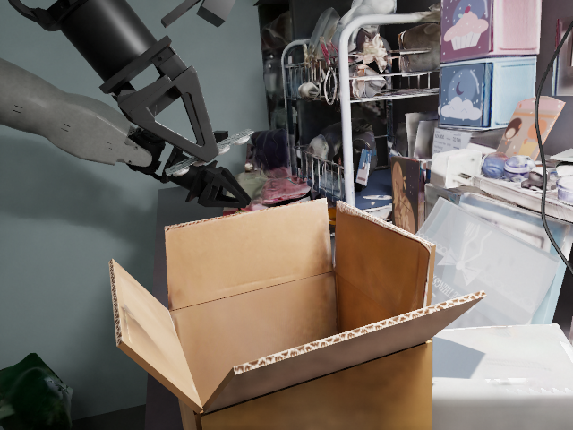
Comparing the black cable at (543, 159) with the spot at (235, 417), the object at greater depth is the black cable at (543, 159).
From the lens, the silver blister pack at (222, 145) is about 43.3 cm away.
The brown cardboard box at (277, 342) sits 42.0 cm from the camera.
Between the white power adapter at (446, 168) and the spot at (56, 277), the one more in the foreground is the white power adapter at (446, 168).
From the black cable at (543, 159) to the white power adapter at (446, 168) it is 13.3 cm.
The image puts the spot at (446, 421) at a depth of 36.3 cm.
